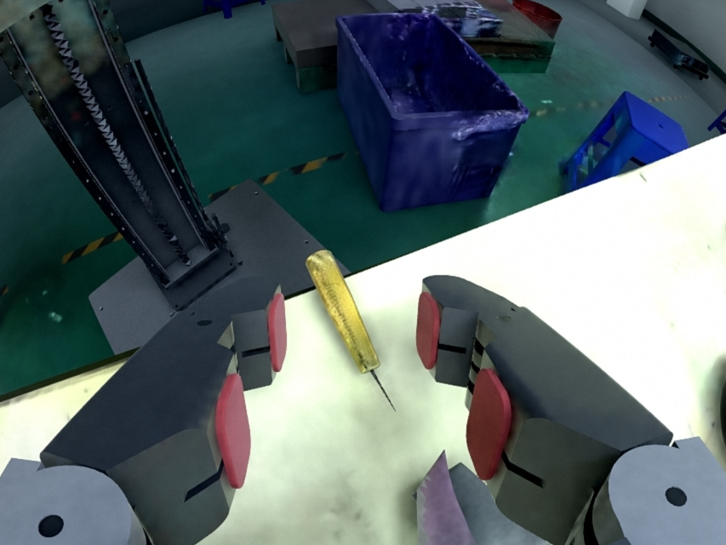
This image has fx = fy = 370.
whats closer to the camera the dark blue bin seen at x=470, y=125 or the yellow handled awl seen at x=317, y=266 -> The yellow handled awl
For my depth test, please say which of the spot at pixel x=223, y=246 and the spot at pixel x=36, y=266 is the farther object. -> The spot at pixel x=36, y=266
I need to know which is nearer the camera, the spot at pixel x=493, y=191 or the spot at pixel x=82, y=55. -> The spot at pixel x=82, y=55
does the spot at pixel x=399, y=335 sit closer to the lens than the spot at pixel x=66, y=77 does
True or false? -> True
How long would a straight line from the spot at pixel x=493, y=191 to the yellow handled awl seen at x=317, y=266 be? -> Around 1.421 m
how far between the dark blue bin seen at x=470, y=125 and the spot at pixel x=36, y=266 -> Around 1.855 m
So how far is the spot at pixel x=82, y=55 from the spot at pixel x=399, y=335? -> Around 0.486 m
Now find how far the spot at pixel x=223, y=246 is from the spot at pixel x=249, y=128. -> Around 1.046 m
